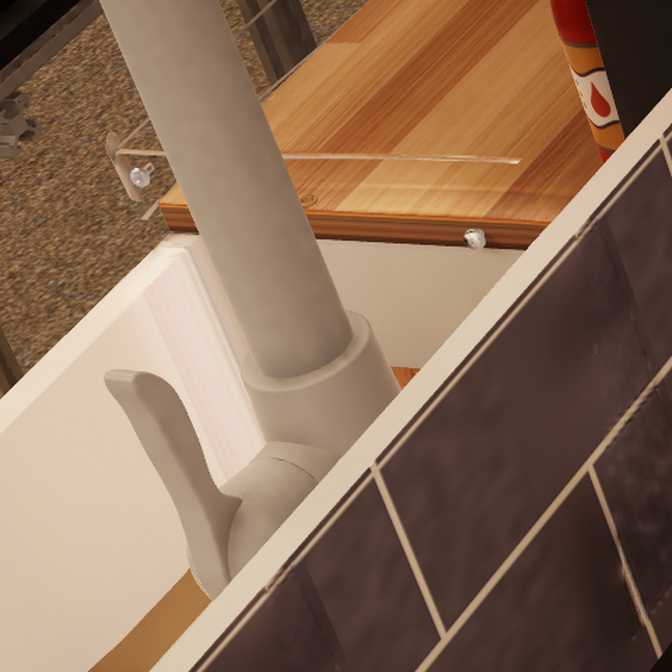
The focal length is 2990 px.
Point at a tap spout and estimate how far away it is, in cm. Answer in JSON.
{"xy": [179, 101], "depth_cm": 69.3}
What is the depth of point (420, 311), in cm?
96.4
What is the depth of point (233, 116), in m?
0.70
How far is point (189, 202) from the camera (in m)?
0.71
